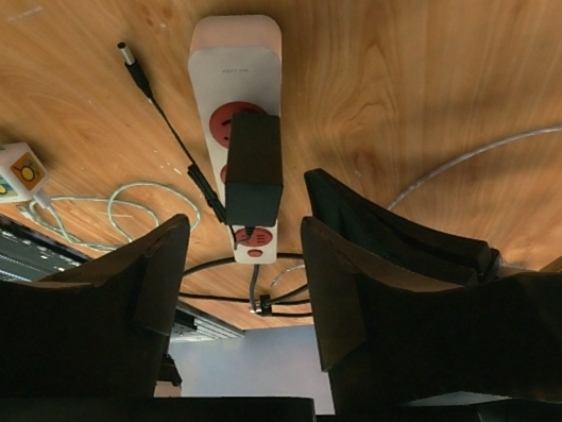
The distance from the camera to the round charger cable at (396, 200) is 29.3cm.
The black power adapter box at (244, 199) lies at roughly 13.9cm from the camera.
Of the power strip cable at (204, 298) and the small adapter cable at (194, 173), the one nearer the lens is the small adapter cable.
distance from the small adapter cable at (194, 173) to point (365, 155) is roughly 13.3cm
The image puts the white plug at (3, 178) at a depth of 19.9cm.
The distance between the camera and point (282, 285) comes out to 49.7cm.
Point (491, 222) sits 34.0cm from the camera.
